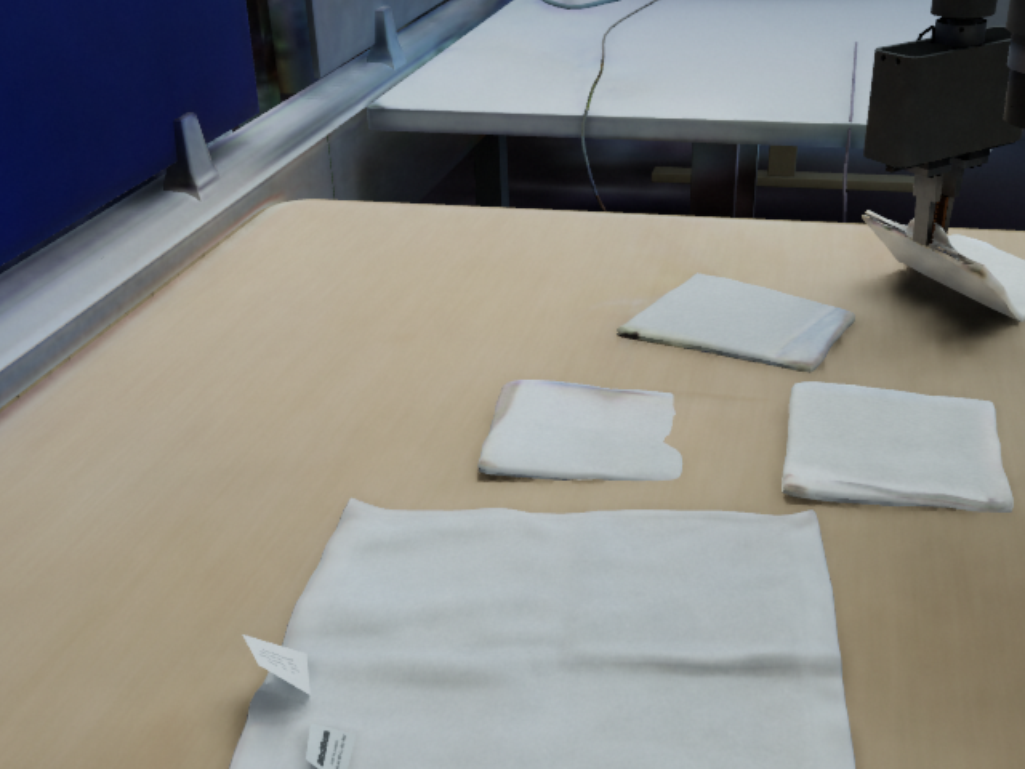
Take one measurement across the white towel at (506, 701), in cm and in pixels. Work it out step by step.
Actual size ~ 30.7 cm
Edge pixels: (253, 696), (847, 710)
Size in the image = sqrt((847 - 253)**2 + (710 - 696)**2) = 594 px
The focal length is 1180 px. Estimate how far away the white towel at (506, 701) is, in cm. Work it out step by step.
Distance = focal length * actual size / size in the image = 1180 * 30.7 / 594 = 61.0 cm
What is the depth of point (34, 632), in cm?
69.3
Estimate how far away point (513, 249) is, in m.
1.203
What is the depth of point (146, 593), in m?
0.720
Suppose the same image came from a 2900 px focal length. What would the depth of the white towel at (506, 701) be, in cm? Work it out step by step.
Distance = focal length * actual size / size in the image = 2900 * 30.7 / 594 = 149.9 cm
